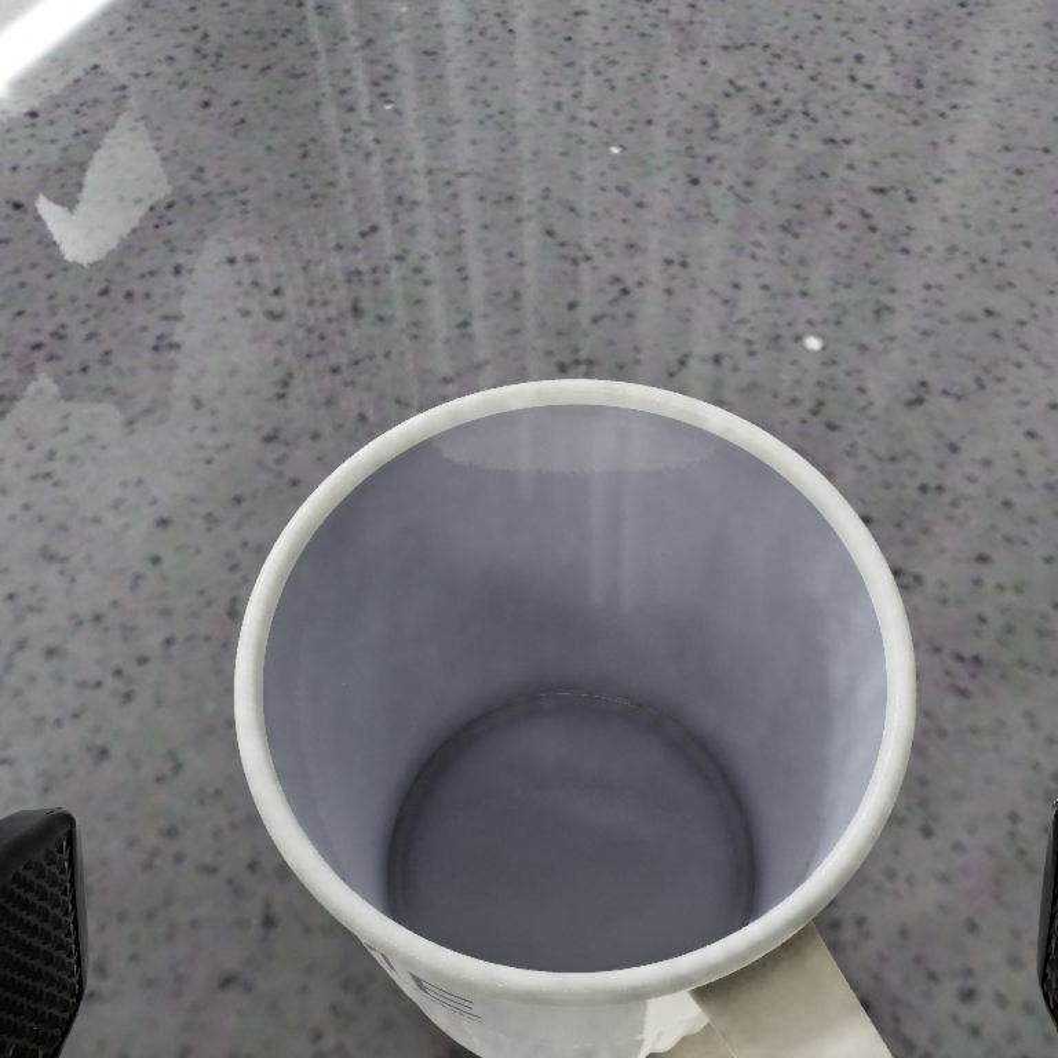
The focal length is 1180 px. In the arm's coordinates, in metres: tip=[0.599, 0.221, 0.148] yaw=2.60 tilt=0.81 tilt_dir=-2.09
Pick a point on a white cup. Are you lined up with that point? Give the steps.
White cup: pixel (486, 736)
Going straight down, the gripper lands at: (566, 1036)
Gap right in the picture ~ -0.015 m
Gap up in the picture ~ 0.055 m
Picture right, in the arm's axes = (cos(yaw), sin(yaw)) = (cos(2.60), sin(2.60)) = (-0.857, 0.516)
Picture up, in the arm's axes = (-sin(yaw), cos(yaw)) = (-0.516, -0.857)
Move = gap right * picture right + gap up * picture up = -0.015 * (-0.857, 0.516) + 0.055 * (-0.516, -0.857) = (-0.016, -0.055) m
Goal = tip + move = (0.599, 0.221) + (-0.016, -0.055) = (0.583, 0.166) m
Distance to move = sqrt((-0.016)**2 + (-0.055)**2) = 0.057 m
Lined up (within 0.02 m)? 0.057 >= 0.02, so no
